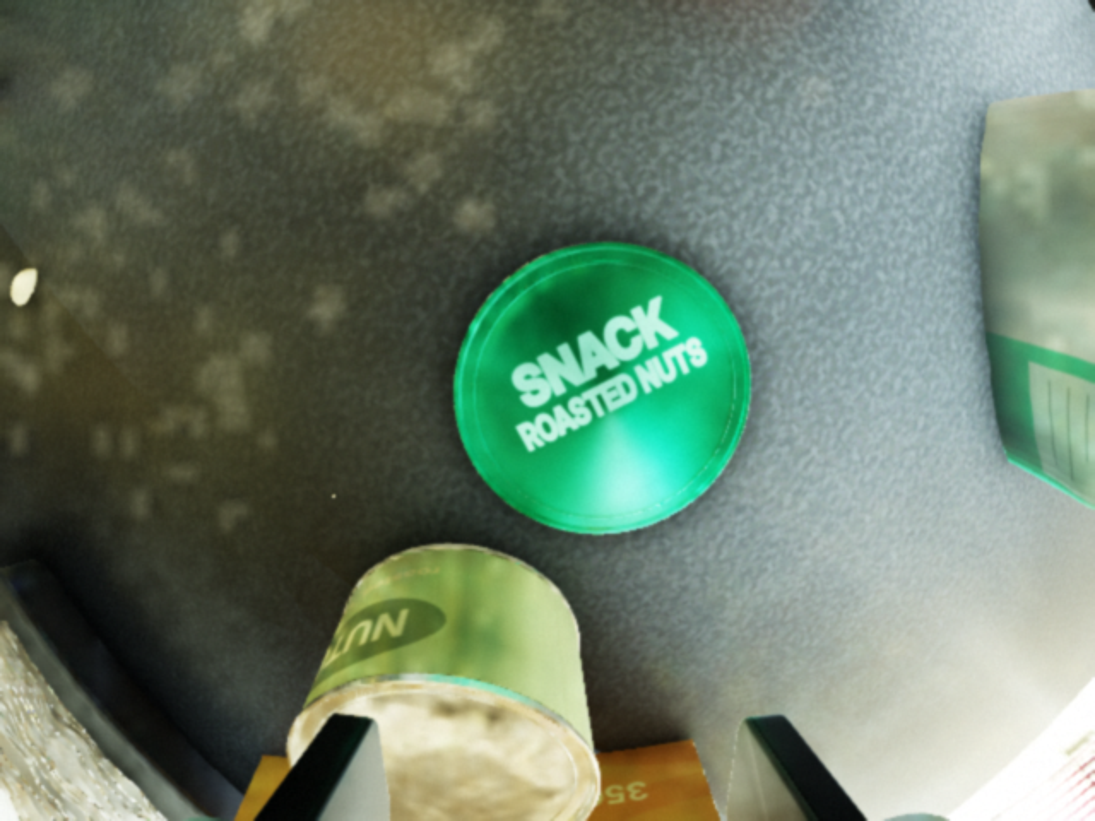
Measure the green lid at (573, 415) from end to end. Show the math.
Actual span: about 8.6 cm
Edges: (496, 493), (707, 282)
Span in pixels = sqrt((707 - 496)^2 + (493 - 282)^2) = 298 px
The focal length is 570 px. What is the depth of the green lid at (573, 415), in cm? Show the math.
Depth = focal length * actual span / span in pixels = 570 * 8.6 / 298 = 16.4 cm
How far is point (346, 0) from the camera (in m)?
0.13
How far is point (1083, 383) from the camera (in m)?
0.12
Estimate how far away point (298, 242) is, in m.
0.15
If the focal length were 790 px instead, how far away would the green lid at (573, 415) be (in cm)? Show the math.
Depth = focal length * actual span / span in pixels = 790 * 8.6 / 298 = 22.8 cm
